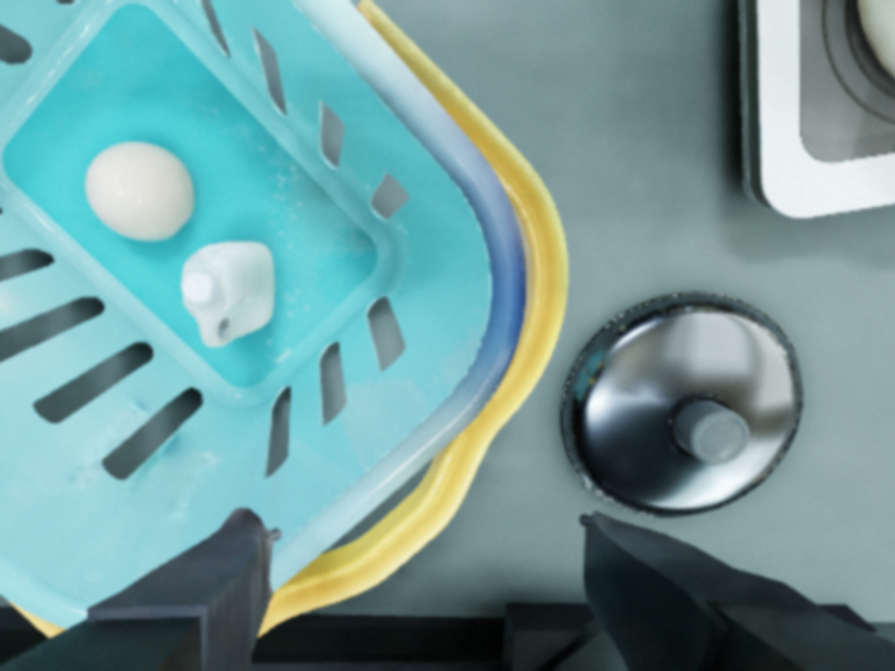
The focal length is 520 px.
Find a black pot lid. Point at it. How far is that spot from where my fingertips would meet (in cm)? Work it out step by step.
Where the fingertips would meet: at (428, 535), depth ≈ 8.8 cm
Black pot lid: at (696, 375), depth ≈ 24.5 cm
Forward = object depth − fingertip depth = 24.5 − 8.8 = 15.7 cm
Right of the fingertips ≈ 14.2 cm
Down from the fingertips ≈ -1.5 cm
Straight-line distance = √(forward² + right² + down²) = √(15.7² + 14.2² + (-1.5)²) = 21.2 cm
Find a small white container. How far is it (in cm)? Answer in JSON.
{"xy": [222, 289], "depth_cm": 19.4}
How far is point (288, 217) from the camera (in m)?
0.247
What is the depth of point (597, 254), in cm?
25.2
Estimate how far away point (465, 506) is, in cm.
28.2
